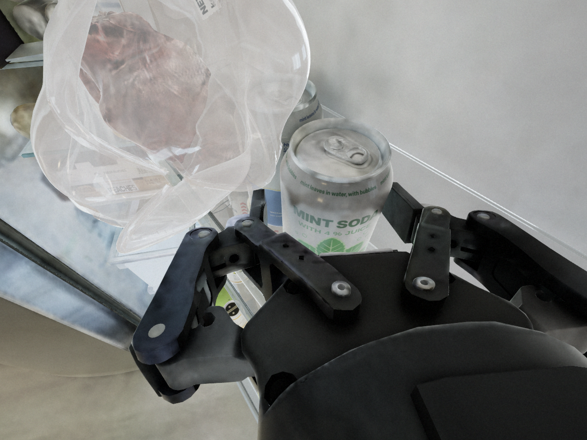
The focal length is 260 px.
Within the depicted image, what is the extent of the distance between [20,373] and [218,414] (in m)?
0.879

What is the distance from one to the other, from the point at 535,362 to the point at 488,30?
136 mm

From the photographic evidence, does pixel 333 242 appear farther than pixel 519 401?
Yes

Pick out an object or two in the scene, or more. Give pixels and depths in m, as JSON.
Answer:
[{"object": "soda can", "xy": [329, 186], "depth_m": 0.127}]

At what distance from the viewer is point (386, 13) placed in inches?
5.51

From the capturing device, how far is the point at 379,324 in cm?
7.3

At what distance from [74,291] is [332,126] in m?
0.831

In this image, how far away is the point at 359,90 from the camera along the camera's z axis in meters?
0.178

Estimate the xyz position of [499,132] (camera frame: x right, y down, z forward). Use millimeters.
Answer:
(101, -43, 127)

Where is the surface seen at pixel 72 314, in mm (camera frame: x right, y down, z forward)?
(-565, 243, 660)

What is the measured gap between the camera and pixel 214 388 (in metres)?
1.075

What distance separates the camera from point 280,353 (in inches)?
2.63

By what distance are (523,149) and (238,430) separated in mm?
1251

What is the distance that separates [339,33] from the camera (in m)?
0.168

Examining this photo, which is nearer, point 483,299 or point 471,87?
point 483,299

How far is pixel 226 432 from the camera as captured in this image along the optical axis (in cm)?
98.8

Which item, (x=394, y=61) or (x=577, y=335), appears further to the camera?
(x=394, y=61)

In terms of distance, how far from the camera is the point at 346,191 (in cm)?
12.7
